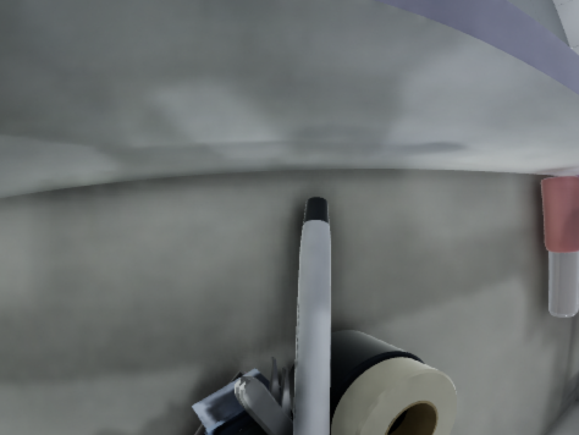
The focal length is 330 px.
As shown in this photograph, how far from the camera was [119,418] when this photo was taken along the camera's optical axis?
4.14 inches

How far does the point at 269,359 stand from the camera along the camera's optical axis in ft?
0.423

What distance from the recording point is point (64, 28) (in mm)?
28

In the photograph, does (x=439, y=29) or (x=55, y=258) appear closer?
(x=439, y=29)

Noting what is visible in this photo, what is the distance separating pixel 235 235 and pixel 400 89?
0.086 meters

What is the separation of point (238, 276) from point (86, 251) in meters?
0.060

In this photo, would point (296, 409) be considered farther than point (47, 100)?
Yes

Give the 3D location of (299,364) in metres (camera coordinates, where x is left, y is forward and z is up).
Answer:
(-0.003, 0.099, -0.047)

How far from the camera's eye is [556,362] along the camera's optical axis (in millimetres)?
219

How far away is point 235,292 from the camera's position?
0.414ft

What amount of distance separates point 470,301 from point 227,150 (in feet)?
0.531

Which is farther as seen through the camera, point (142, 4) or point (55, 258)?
point (55, 258)

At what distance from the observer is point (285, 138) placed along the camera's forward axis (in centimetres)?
8.9

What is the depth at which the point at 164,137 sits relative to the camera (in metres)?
0.074

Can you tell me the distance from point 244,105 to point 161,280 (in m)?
0.080

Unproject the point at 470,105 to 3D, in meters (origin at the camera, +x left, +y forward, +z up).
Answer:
(-0.042, 0.067, 0.027)

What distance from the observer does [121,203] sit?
113 mm

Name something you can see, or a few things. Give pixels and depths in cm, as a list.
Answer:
- pink capped bottle (560, 212): 18.4 cm
- cream tape roll (371, 394): 9.0 cm
- white marker (314, 332): 10.2 cm
